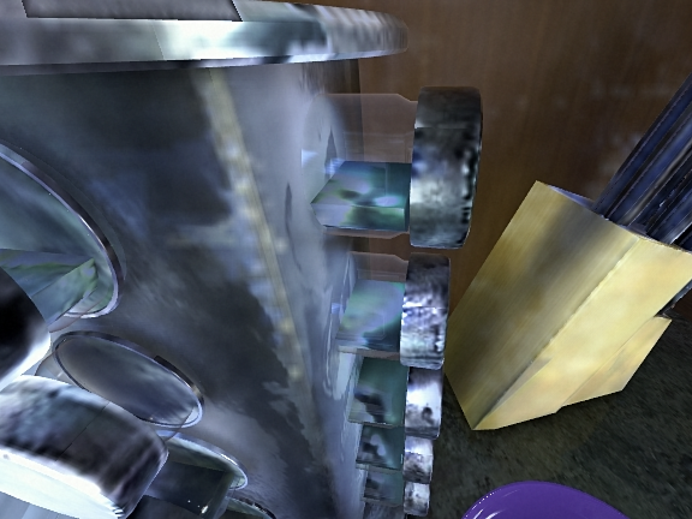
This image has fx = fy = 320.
the spot at 250,359 z-depth (centimetres)	9.7
sensor-to-spot at 228,397 distance (centimetres)	11.2
range offset the spot at 210,347 behind the spot at 314,7 (centimetres)	4.7
Euclidean the spot at 210,347–the spot at 132,192 (centimetres)	4.8
the spot at 132,192 camera depth (centimetres)	7.1
